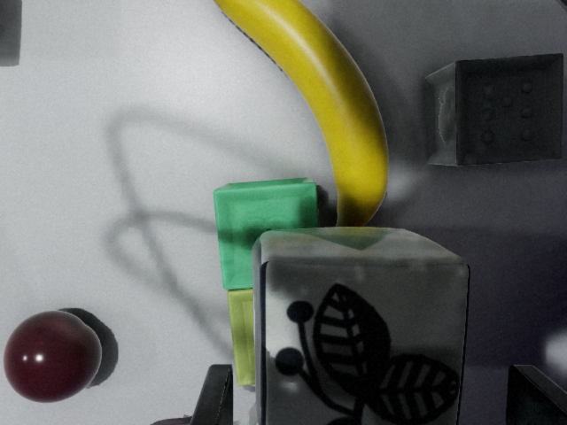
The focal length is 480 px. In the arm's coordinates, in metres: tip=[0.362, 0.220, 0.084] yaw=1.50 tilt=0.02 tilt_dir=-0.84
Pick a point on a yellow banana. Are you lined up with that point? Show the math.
Yellow banana: pixel (342, 117)
Where the gripper would land: (354, 354)
Gap right in the picture ≈ 0.006 m (measured parallel to the ground, though from here the point appears left of the landing spot)
Gap up in the picture ≈ 0.093 m
Picture right, in the arm's axes = (cos(yaw), sin(yaw)) = (cos(1.50), sin(1.50)) = (0.071, 0.997)
Picture up, in the arm's axes = (-sin(yaw), cos(yaw)) = (-0.997, 0.071)
Move = gap right × picture right + gap up × picture up = 0.006 × (0.071, 0.997) + 0.093 × (-0.997, 0.071) = (-0.092, 0.013) m
Goal = tip + move = (0.362, 0.220) + (-0.092, 0.013) = (0.270, 0.233) m
Length of the move = √((-0.092)² + 0.013²) = 0.093 m
Lined up (within 0.02 m)? 0.093 ≥ 0.02, so no
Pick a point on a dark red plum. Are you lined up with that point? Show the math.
Dark red plum: pixel (39, 346)
Where the gripper would land: (354, 354)
Gap right in the picture ≈ -0.162 m
Gap up in the picture ≈ -0.036 m
Picture right, in the arm's axes = (cos(yaw), sin(yaw)) = (cos(1.50), sin(1.50)) = (0.071, 0.997)
Picture up, in the arm's axes = (-sin(yaw), cos(yaw)) = (-0.997, 0.071)
Move = gap right × picture right + gap up × picture up = -0.162 × (0.071, 0.997) + (-0.036) × (-0.997, 0.071) = (0.024, -0.164) m
Goal = tip + move = (0.362, 0.220) + (0.024, -0.164) = (0.386, 0.056) m
Length of the move = √(0.024² + (-0.164)²) = 0.166 m
Lined up (within 0.02 m)? 0.166 ≥ 0.02, so no
